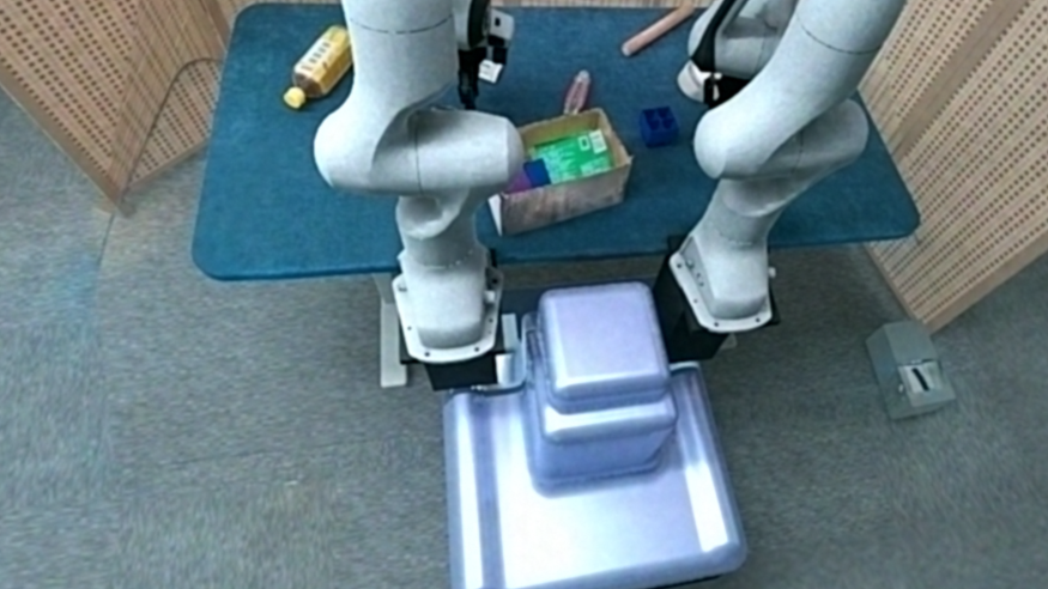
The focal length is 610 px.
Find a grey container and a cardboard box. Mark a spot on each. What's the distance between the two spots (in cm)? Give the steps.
Grey container: at (910, 383), depth ~ 181.4 cm
Cardboard box: at (532, 210), depth ~ 111.3 cm
Gap across the image ~ 113.0 cm
Depth gap = 181.4 - 111.3 = 70.1 cm
Straight-line distance = sqrt(gap across the image**2 + depth gap**2) = sqrt(113.0**2 + 70.1**2) = 133.0 cm
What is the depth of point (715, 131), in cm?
82.1
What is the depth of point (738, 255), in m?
1.040
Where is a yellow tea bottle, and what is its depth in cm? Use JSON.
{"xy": [333, 46], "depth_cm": 125.3}
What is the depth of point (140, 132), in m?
1.791
